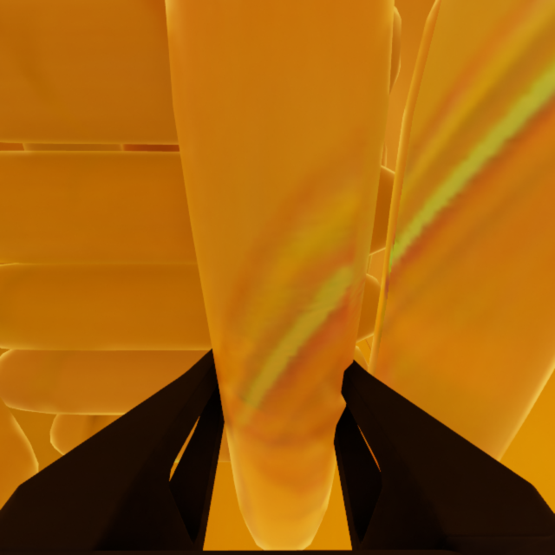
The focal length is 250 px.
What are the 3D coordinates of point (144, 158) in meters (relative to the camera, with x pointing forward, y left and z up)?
(0.104, 0.055, 0.049)

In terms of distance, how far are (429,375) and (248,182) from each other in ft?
0.247

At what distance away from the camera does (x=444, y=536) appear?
0.117 ft

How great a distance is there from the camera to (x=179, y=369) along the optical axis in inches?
5.94

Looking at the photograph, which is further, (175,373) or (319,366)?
(175,373)

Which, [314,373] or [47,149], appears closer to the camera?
[314,373]

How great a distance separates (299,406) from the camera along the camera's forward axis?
7.5cm

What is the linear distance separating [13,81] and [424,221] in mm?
132

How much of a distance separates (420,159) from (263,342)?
60 mm

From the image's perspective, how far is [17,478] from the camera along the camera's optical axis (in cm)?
14.3

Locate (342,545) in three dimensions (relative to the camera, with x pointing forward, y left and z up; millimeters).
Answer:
(171, -44, -181)

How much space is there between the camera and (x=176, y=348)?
0.136 m

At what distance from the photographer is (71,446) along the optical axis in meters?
0.175

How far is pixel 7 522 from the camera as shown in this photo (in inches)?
1.45

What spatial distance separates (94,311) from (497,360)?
157 millimetres

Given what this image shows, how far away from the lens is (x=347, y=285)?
6.2 centimetres

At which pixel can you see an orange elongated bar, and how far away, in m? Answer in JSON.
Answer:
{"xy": [268, 193], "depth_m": 0.048}

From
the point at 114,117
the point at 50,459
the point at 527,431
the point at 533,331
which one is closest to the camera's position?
the point at 533,331
